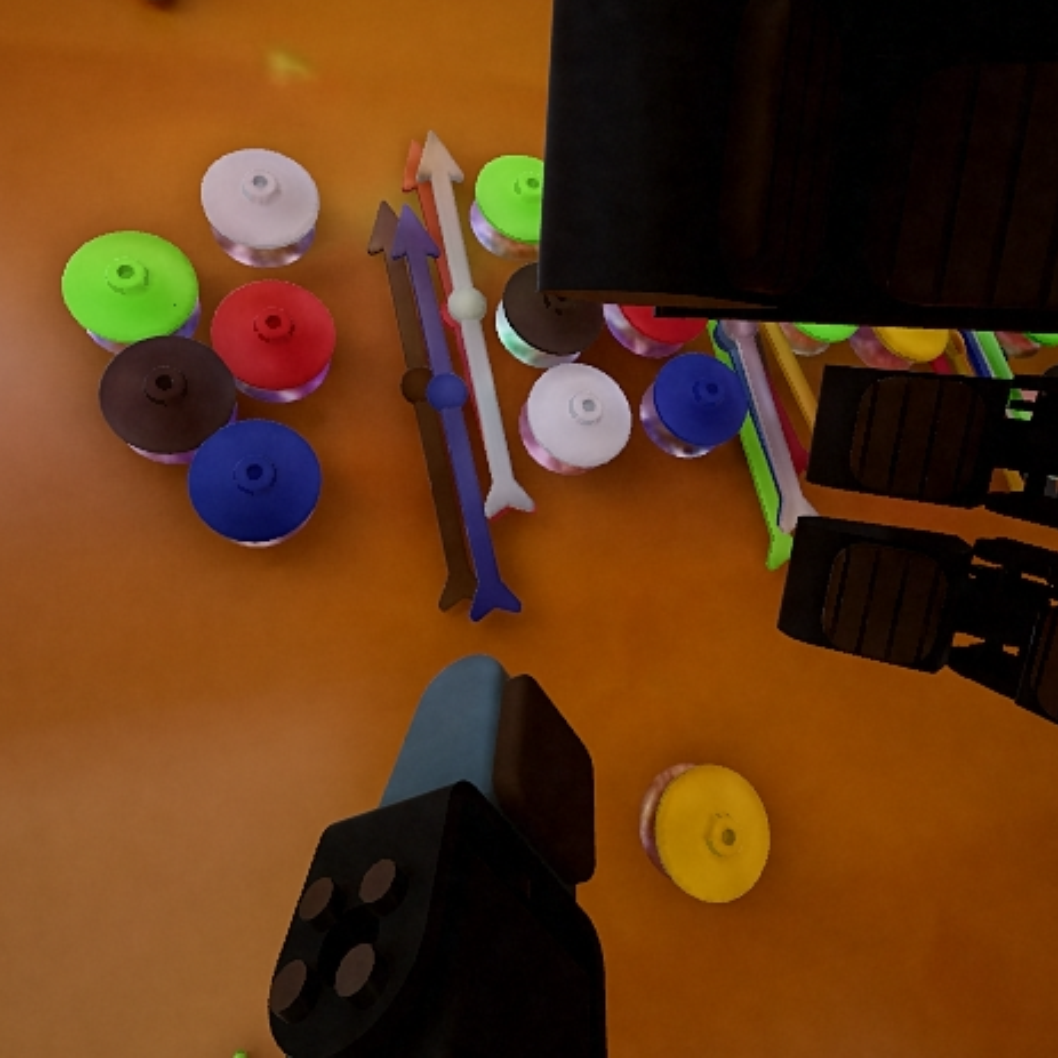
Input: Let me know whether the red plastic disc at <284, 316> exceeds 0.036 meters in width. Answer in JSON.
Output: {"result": false}
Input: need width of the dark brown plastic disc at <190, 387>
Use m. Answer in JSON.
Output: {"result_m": 0.024}
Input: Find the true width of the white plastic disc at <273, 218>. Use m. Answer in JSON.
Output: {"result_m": 0.024}
